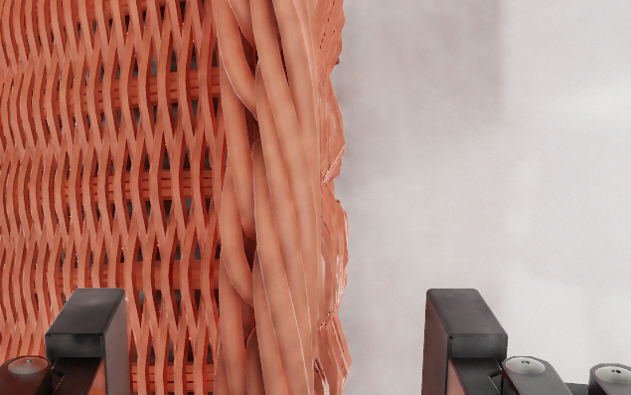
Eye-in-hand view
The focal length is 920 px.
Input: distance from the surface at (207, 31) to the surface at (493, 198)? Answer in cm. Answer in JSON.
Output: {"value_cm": 7.9}
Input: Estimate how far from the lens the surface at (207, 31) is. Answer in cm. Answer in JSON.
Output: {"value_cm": 21.7}
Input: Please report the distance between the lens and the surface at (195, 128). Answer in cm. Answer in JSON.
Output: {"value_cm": 21.9}
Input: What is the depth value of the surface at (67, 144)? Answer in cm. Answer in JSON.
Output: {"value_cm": 23.8}
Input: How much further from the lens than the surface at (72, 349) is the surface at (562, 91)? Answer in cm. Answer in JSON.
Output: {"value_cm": 6.6}
